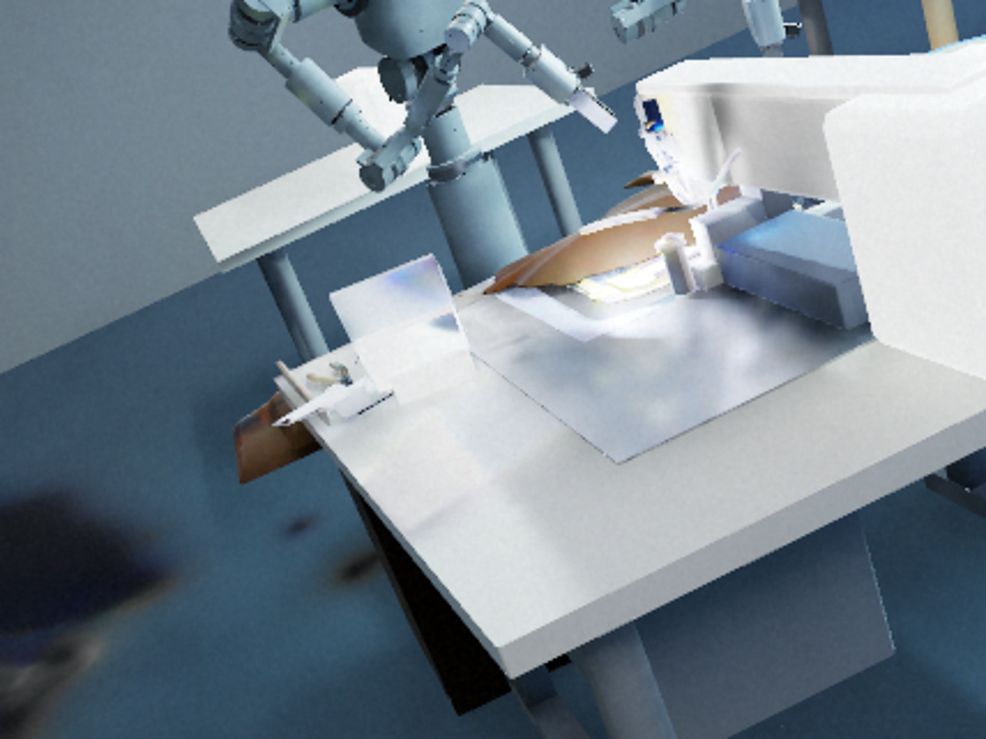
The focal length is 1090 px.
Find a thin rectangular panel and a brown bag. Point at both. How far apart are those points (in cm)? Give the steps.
Thin rectangular panel: at (378, 323), depth ≈ 165.3 cm
Brown bag: at (259, 459), depth ≈ 206.7 cm
Offset in the image plane ≈ 30.8 cm
Depth offset = 206.7 − 165.3 = 41.4 cm
Straight-line distance = √(offset in the image plane² + depth offset²) = √(30.8² + 41.4²) = 51.6 cm
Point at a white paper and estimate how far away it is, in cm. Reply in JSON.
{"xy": [344, 399], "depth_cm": 175.0}
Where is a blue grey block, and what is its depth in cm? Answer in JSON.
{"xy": [752, 258], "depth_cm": 148.7}
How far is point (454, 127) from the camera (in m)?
2.458
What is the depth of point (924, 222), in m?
1.093
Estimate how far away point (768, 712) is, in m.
1.480
